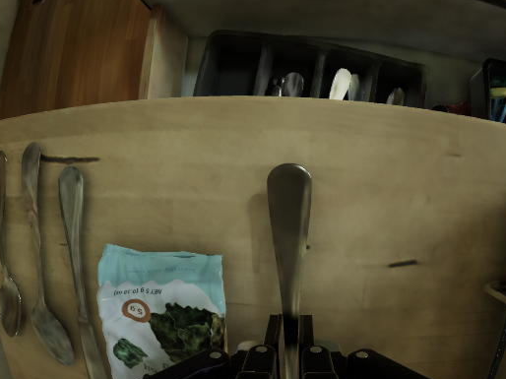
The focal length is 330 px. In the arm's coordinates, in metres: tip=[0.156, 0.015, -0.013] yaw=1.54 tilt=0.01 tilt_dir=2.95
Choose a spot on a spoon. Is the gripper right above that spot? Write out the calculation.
Spoon: at (59, 338)
Where the gripper would land: (292, 303)
Gap right in the image ≈ -0.193 m
Gap up in the image ≈ -0.039 m
Image right, in the arm's axes = (cos(yaw), sin(yaw)) = (cos(1.54), sin(1.54)) = (0.031, 1.000)
Image up, in the arm's axes = (-sin(yaw), cos(yaw)) = (-1.000, 0.031)
Move = gap right × image right + gap up × image up = -0.193 × (0.031, 1.000) + (-0.039) × (-1.000, 0.031) = (0.033, -0.194) m
Target = tip + move = (0.156, 0.015) + (0.033, -0.194) = (0.189, -0.179) m
Length of the move = √(0.033² + (-0.194)²) = 0.197 m
Lined up (within 0.02 m)? 0.197 ≥ 0.02, so no
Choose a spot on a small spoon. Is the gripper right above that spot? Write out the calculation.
Small spoon: at (10, 308)
Where the gripper would land: (292, 303)
Gap right in the image ≈ -0.263 m
Gap up in the image ≈ -0.024 m
Image right, in the arm's axes = (cos(yaw), sin(yaw)) = (cos(1.54), sin(1.54)) = (0.031, 1.000)
Image up, in the arm's axes = (-sin(yaw), cos(yaw)) = (-1.000, 0.031)
Move = gap right × image right + gap up × image up = -0.263 × (0.031, 1.000) + (-0.024) × (-1.000, 0.031) = (0.016, -0.264) m
Target = tip + move = (0.156, 0.015) + (0.016, -0.264) = (0.172, -0.249) m
Length of the move = √(0.016² + (-0.264)²) = 0.264 m
Lined up (within 0.02 m)? 0.264 ≥ 0.02, so no
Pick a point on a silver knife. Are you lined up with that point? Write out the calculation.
Silver knife: at (74, 200)
Where the gripper would land: (292, 303)
Gap right in the image ≈ -0.157 m
Gap up in the image ≈ 0.072 m
Image right, in the arm's axes = (cos(yaw), sin(yaw)) = (cos(1.54), sin(1.54)) = (0.031, 1.000)
Image up, in the arm's axes = (-sin(yaw), cos(yaw)) = (-1.000, 0.031)
Move = gap right × image right + gap up × image up = -0.157 × (0.031, 1.000) + 0.072 × (-1.000, 0.031) = (-0.077, -0.155) m
Target = tip + move = (0.156, 0.015) + (-0.077, -0.155) = (0.079, -0.140) m
Length of the move = √((-0.077)² + (-0.155)²) = 0.173 m
Lined up (within 0.02 m)? 0.173 ≥ 0.02, so no
